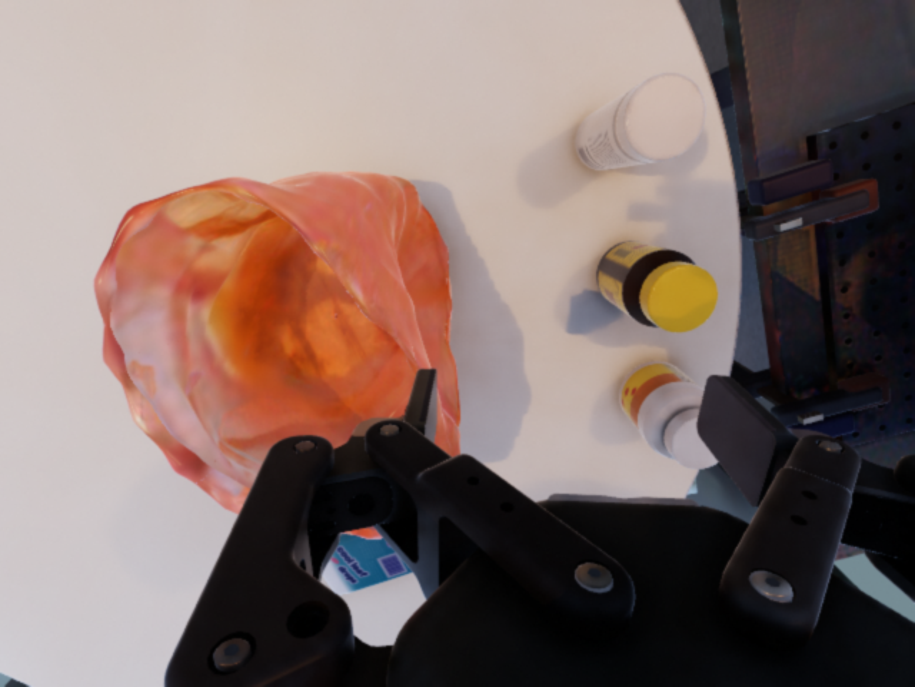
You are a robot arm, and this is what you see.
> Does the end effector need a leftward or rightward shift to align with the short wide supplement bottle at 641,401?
right
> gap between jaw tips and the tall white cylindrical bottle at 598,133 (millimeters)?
197
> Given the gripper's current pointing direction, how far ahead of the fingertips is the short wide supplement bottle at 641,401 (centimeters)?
17.7
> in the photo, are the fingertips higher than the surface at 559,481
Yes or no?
Yes.
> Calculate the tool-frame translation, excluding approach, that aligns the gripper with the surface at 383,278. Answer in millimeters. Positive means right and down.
(-79, -13)
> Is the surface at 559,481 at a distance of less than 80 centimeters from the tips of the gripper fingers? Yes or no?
Yes.
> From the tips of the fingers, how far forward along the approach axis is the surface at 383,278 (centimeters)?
8.9
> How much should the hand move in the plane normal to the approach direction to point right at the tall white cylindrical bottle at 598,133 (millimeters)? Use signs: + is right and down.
(43, -83)
